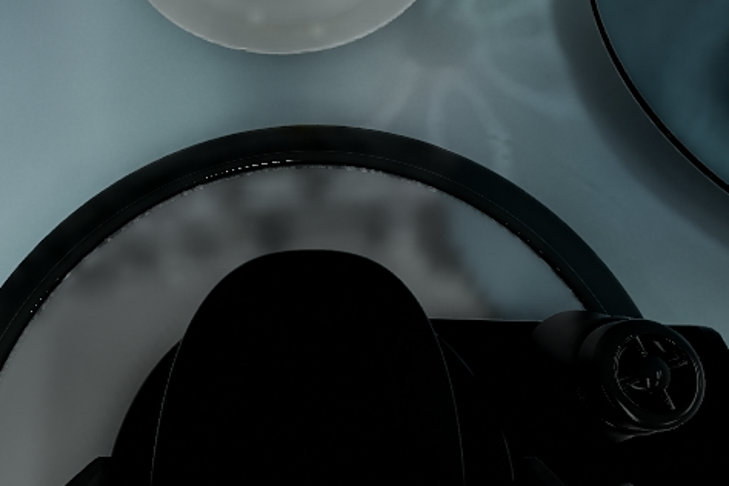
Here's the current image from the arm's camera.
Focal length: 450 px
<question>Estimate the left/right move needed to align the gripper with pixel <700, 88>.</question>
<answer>right by 0.126 meters</answer>
